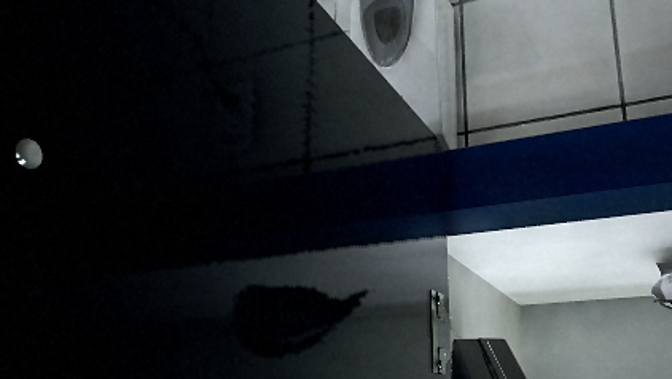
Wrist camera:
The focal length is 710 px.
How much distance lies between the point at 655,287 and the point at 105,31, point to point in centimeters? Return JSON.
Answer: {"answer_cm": 49.0}
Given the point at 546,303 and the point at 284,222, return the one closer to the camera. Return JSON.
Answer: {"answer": "point at 284,222"}
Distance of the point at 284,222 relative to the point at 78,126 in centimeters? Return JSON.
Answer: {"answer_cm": 12.2}
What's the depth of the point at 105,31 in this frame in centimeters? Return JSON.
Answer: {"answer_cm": 23.8}
